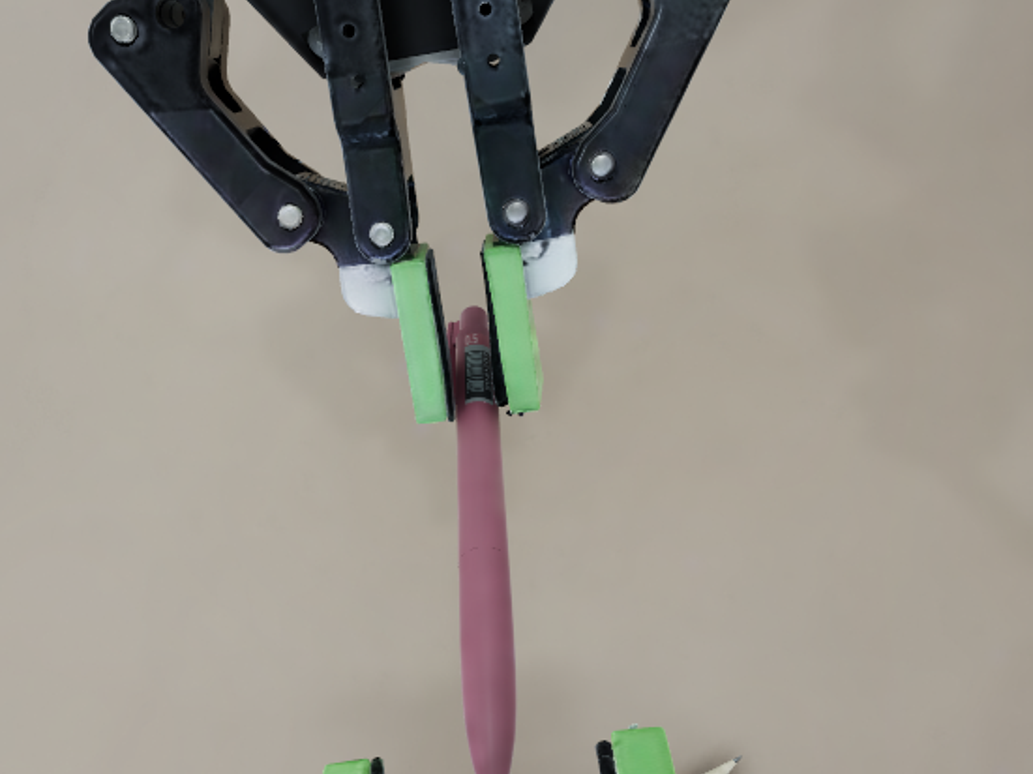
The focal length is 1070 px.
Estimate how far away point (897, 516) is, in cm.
38.9
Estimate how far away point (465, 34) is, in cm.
20.3
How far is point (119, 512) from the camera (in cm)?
43.0
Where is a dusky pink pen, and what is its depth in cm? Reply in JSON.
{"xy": [494, 621], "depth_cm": 19.3}
